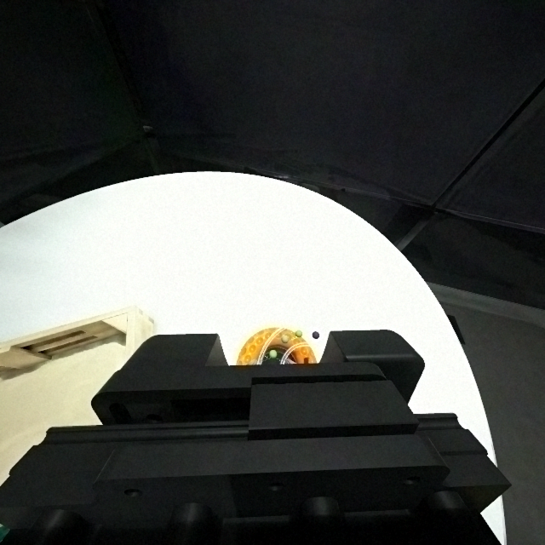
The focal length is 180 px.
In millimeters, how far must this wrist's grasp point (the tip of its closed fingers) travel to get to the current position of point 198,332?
171

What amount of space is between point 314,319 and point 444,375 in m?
0.199

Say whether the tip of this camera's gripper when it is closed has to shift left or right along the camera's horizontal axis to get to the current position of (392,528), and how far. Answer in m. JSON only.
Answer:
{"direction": "right", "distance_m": 0.022}

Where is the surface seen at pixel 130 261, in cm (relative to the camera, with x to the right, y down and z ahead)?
(-27.7, -2.2, 35.1)

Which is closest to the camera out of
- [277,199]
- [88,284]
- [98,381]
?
[98,381]

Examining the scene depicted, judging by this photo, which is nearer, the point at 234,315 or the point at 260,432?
the point at 260,432

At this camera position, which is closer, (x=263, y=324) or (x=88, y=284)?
(x=263, y=324)

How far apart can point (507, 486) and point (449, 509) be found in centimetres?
1.1

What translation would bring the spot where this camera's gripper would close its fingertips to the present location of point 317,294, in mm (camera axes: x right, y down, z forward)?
(85, -36, 183)

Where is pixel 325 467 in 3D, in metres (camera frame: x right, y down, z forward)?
(0.007, 0.027, 0.025)

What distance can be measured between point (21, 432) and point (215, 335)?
34.3 centimetres

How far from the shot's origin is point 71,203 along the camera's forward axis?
0.443 m

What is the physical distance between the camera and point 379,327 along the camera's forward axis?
30.1 centimetres

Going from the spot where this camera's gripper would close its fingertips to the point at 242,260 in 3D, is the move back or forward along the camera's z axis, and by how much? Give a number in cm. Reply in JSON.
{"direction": "forward", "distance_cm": 22.0}

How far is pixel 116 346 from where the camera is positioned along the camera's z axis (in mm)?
257

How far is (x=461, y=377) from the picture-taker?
0.263 metres

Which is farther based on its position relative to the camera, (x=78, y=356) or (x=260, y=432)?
(x=78, y=356)

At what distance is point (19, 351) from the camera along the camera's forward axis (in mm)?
210

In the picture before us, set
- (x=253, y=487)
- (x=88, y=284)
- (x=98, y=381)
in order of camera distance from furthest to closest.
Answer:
(x=88, y=284) > (x=98, y=381) > (x=253, y=487)

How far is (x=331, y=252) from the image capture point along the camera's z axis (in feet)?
1.308

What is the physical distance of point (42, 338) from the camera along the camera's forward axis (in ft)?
0.699

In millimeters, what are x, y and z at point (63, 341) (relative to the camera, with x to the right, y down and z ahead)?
(-269, 88, 230)

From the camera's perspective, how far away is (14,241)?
14.24 inches

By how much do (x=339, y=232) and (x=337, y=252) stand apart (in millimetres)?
69

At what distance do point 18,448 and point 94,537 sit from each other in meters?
0.328

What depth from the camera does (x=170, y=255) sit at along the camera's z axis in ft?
1.200

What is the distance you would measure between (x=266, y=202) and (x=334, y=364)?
0.509 meters
